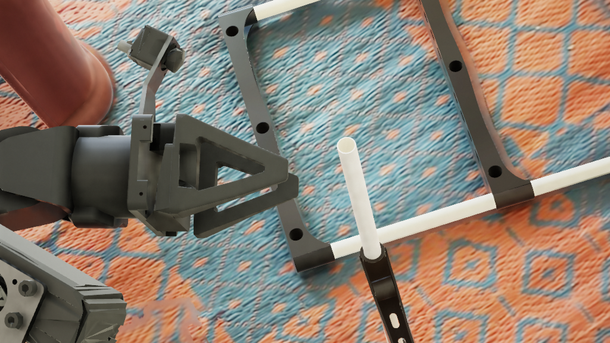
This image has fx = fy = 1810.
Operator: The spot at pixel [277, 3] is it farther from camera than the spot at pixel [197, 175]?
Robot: Yep
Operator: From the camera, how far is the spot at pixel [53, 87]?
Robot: About 1.69 metres
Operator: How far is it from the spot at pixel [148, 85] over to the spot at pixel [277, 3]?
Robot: About 0.56 metres
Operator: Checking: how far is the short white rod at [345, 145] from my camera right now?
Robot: About 1.27 metres
